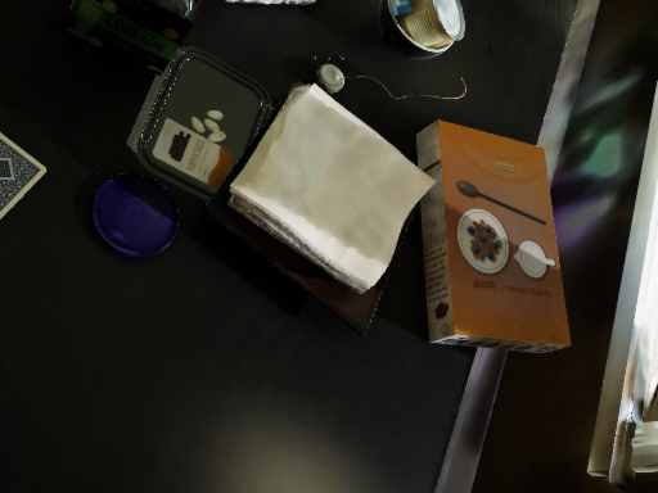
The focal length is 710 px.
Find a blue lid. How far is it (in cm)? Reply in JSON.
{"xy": [134, 211], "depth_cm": 71.7}
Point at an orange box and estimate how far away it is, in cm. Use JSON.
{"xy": [517, 297], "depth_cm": 89.6}
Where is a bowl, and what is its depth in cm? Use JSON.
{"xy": [404, 41], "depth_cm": 92.3}
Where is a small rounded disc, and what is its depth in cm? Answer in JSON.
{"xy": [324, 78], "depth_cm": 87.9}
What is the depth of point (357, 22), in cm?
97.3
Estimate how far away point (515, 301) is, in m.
0.893
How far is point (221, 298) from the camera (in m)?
0.745
